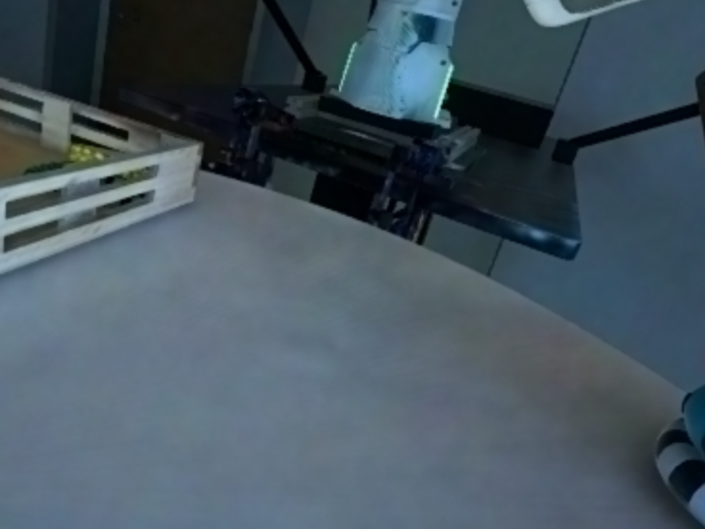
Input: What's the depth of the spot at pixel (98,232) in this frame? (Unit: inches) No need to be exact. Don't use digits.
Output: Fifteen inches
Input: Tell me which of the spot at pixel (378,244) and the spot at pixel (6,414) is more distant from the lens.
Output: The spot at pixel (378,244)
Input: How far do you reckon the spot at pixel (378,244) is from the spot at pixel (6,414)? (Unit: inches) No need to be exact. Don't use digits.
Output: Fourteen inches
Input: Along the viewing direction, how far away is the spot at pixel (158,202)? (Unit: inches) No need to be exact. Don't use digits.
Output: Seventeen inches
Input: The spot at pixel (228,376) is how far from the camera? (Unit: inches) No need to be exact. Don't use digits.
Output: Eleven inches
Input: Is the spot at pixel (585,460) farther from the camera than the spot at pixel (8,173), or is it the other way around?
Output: The spot at pixel (8,173)
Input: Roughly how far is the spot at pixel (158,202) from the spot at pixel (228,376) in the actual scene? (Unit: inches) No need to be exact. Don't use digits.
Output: Eight inches
